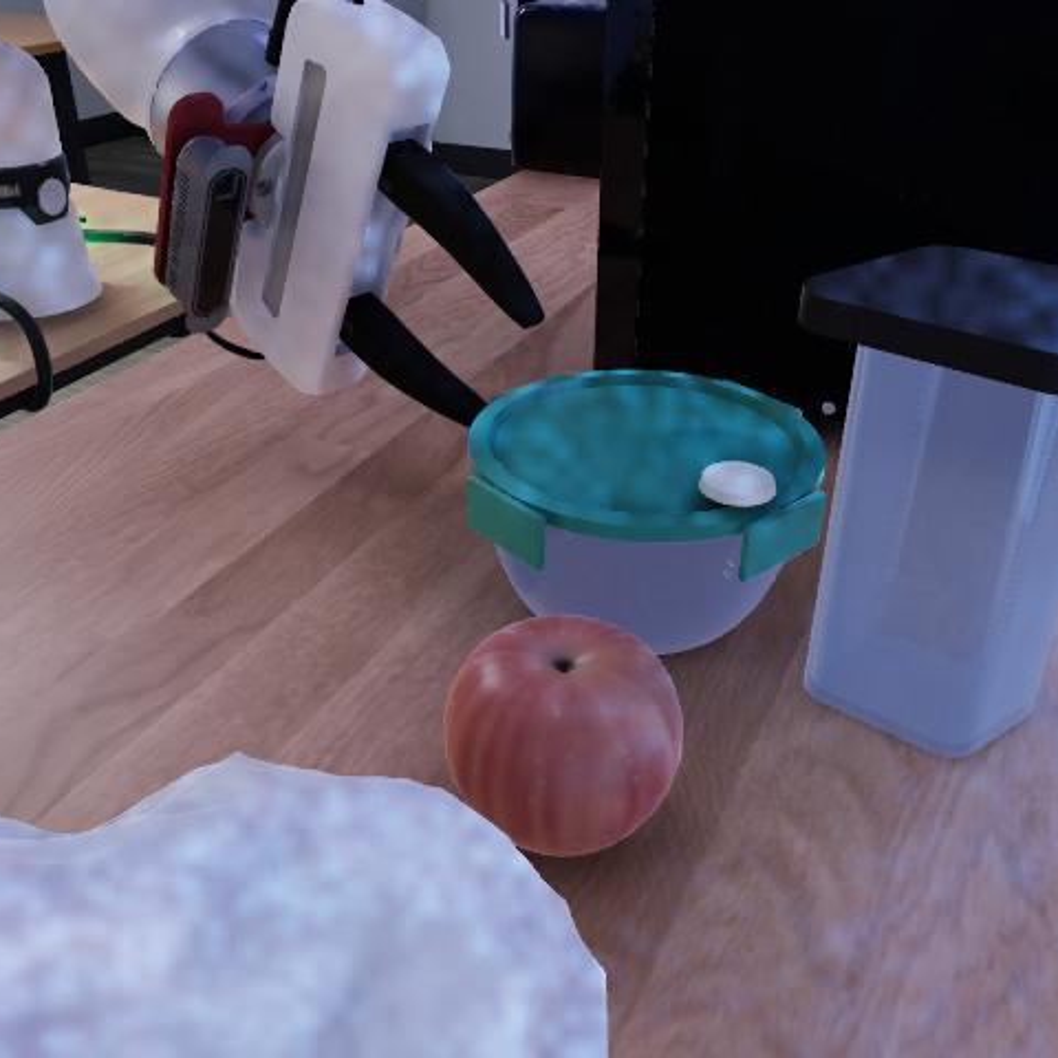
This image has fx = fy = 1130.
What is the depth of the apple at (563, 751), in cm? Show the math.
Real span: about 7.4 cm
Opposite edges: (563, 615), (563, 857)
Apparent span = 857 - 615 = 242 px
Depth = focal length * real span / apparent span = 1130 * 7.4 / 242 = 34.6 cm
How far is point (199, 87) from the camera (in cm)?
53.8
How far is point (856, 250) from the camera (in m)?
0.57
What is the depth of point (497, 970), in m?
0.20
